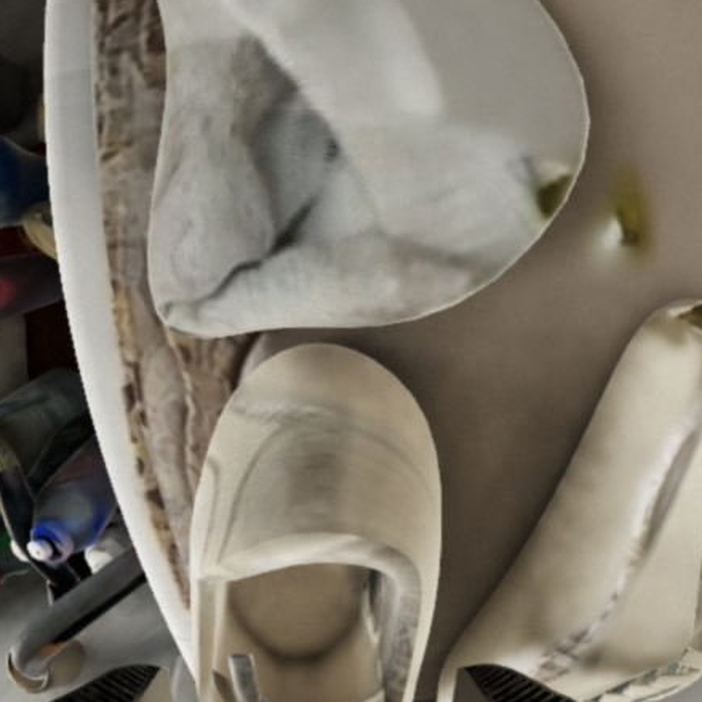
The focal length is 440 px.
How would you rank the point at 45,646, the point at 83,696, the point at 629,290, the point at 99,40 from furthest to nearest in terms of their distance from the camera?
the point at 45,646 → the point at 629,290 → the point at 99,40 → the point at 83,696

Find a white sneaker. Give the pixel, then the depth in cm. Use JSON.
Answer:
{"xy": [322, 624], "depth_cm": 14.4}

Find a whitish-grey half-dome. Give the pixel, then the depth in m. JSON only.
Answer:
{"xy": [323, 31], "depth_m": 0.086}

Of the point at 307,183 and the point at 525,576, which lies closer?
the point at 307,183

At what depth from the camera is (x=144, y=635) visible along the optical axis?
306 mm

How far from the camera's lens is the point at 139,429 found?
0.140 m

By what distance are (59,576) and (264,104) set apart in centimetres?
33.5

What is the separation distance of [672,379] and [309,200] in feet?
0.408

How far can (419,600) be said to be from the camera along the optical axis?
93mm

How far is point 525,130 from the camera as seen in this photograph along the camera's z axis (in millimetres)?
91

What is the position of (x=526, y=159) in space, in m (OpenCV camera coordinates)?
(0.041, -0.043, 0.090)

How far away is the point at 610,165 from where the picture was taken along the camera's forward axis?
127mm

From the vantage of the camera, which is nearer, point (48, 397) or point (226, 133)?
point (226, 133)

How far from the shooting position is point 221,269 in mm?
93

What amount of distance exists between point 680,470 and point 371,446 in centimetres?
10.2

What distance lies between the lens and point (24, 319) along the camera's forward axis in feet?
1.350

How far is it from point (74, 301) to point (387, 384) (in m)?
0.105

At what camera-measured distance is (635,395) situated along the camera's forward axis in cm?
13.1

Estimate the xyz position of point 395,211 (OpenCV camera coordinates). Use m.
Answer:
(0.009, -0.027, 0.085)
